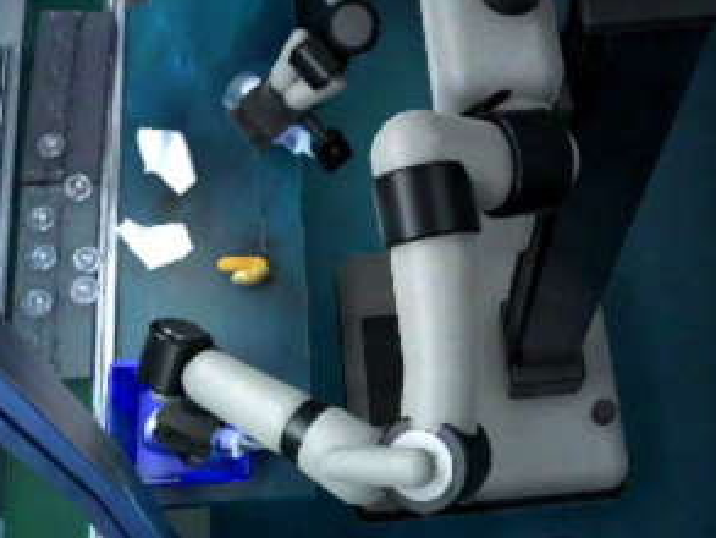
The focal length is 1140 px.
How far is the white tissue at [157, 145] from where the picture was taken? It's about 156 centimeters away.
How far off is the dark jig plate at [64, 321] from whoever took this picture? Roughly 145 centimeters.
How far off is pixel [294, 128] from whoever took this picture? Depth: 151 centimeters.
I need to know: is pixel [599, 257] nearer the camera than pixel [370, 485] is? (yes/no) no
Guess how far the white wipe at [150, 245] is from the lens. Roughly 150 centimeters from the viewpoint.
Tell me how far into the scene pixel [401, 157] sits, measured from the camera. Around 96 centimeters.
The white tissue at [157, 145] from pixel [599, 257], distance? Straight line: 61 centimeters.
